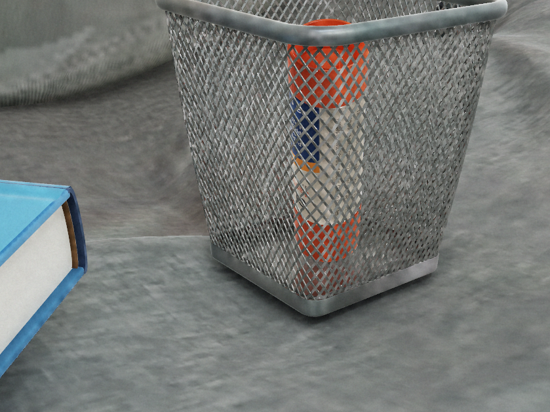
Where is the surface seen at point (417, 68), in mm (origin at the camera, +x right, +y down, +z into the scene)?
(48, -46, 301)

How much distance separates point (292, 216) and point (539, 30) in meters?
0.343

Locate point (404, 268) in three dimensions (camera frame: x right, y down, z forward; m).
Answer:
(0.050, 0.024, 0.347)

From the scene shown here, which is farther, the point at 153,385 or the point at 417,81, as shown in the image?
the point at 417,81

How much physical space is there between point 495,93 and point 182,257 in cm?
25.5

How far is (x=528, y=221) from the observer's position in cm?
40.0

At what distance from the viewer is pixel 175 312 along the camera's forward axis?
33.3 centimetres

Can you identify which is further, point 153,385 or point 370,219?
point 370,219

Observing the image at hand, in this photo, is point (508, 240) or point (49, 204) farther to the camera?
point (508, 240)

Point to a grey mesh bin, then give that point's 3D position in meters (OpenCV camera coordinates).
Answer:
(374, 264), at (0.037, 0.022, 0.334)

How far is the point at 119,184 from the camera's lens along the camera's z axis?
513 mm

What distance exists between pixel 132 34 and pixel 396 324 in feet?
1.010

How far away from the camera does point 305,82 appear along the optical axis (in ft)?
0.920

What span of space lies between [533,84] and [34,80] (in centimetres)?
29.6

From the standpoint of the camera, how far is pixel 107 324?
1.028 ft

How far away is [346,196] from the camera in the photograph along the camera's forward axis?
0.333 m

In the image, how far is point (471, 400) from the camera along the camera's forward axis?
0.849 ft

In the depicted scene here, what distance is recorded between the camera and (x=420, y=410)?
0.255 m
